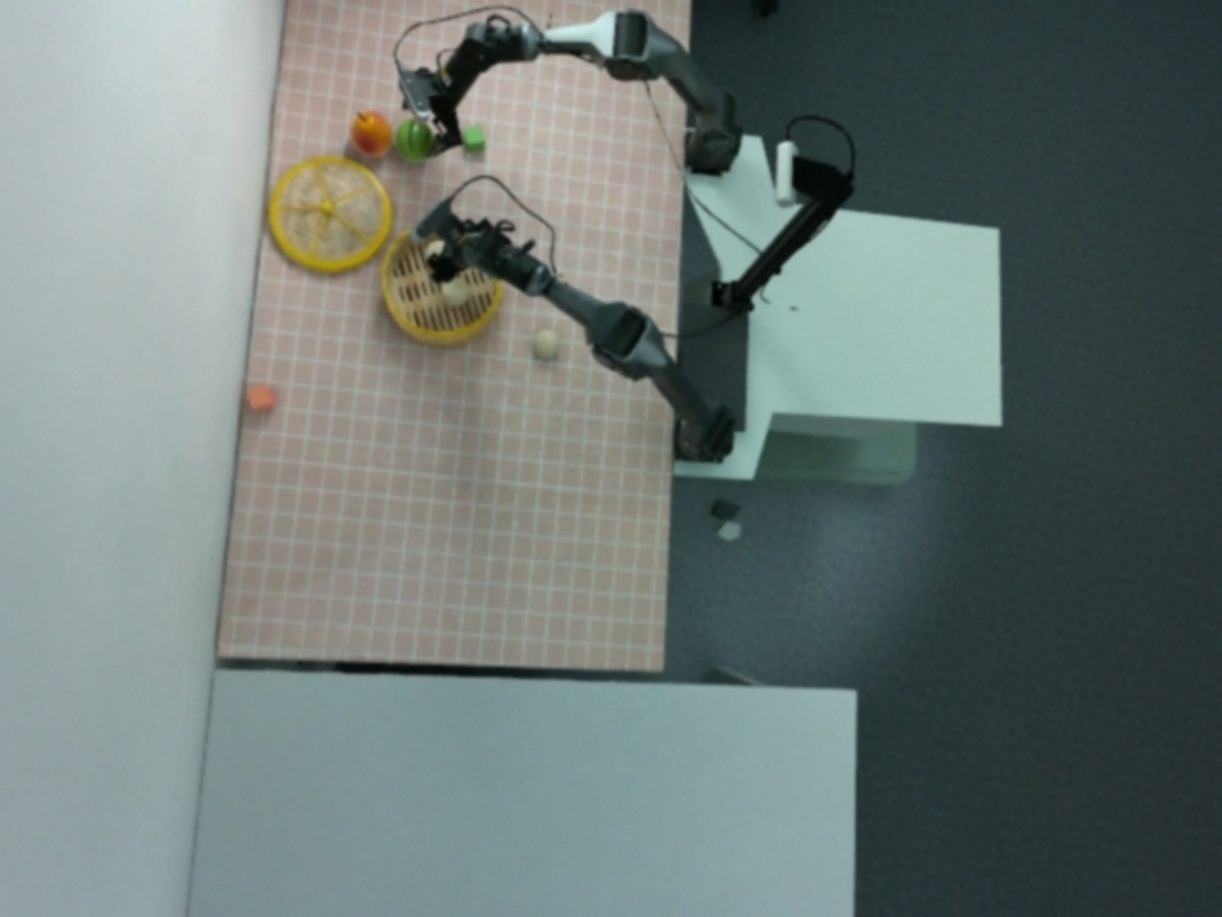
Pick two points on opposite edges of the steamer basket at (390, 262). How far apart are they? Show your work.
Physical size ≈ 22.3 cm
Edge pixels: (385, 256), (484, 330)
Apparent size = √((484 - 385)² + (330 - 256)²) = 124 px
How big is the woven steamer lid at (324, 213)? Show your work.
Physical size ≈ 22.0 cm
Edge pixels: (269, 213), (391, 213)
Apparent size = 391 - 269 = 122 px
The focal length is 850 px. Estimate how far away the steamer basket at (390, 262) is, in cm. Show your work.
Depth = focal length · physical size / apparent size = 850 · 22.3 / 124 = 152.9 cm
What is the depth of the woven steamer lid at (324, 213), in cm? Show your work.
Depth = focal length · physical size / apparent size = 850 · 22.0 / 122 = 153.3 cm
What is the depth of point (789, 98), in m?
2.628
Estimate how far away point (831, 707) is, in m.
1.653
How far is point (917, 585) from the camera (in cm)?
249.2
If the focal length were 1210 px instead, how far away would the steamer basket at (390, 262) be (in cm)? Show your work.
Depth = focal length · physical size / apparent size = 1210 · 22.3 / 124 = 217.6 cm
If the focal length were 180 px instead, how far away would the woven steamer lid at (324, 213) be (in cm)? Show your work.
Depth = focal length · physical size / apparent size = 180 · 22.0 / 122 = 32.5 cm
